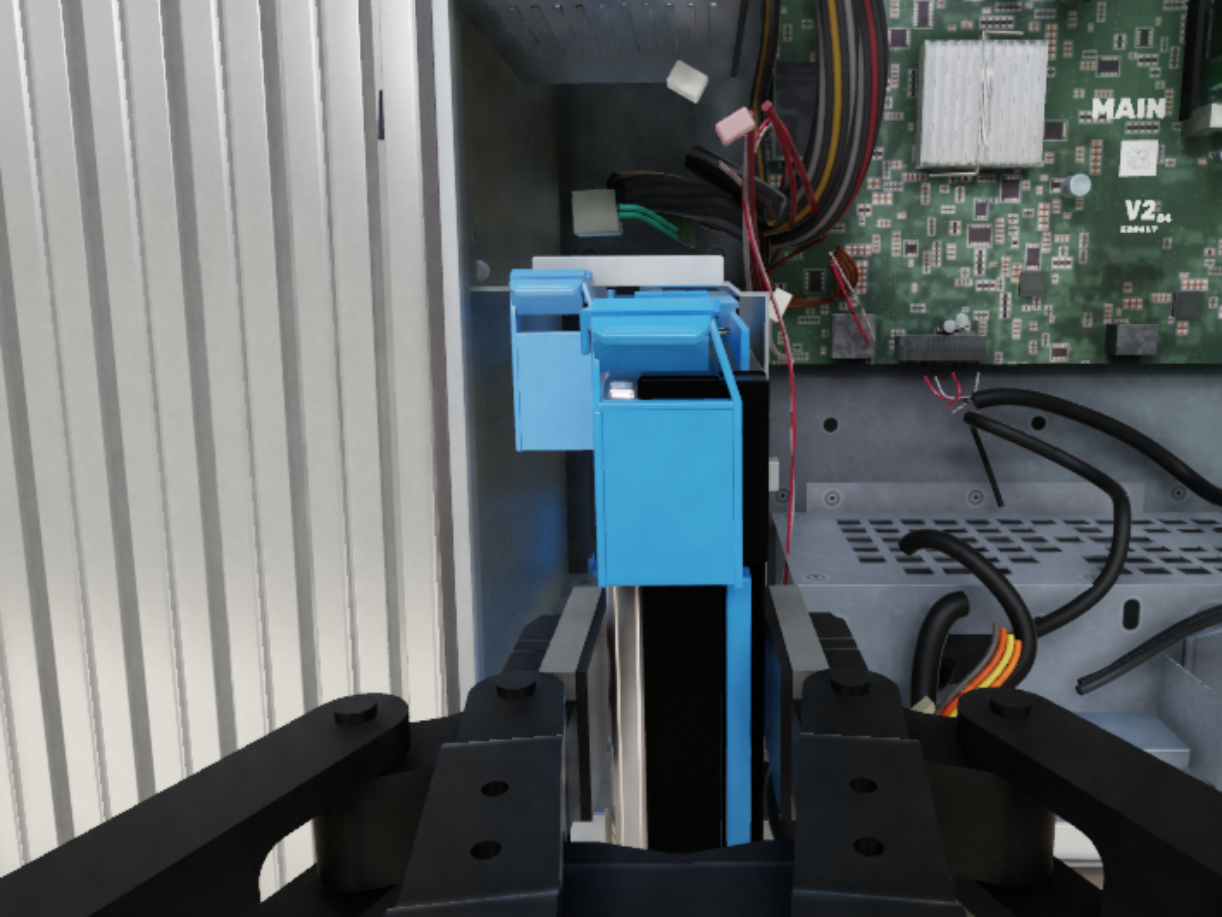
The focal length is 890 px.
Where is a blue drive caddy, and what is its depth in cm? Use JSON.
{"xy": [714, 474], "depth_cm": 12.6}
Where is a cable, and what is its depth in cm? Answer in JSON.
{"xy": [1026, 647], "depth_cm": 24.0}
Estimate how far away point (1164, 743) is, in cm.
26.0
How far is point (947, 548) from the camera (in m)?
0.25
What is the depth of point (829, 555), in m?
0.30
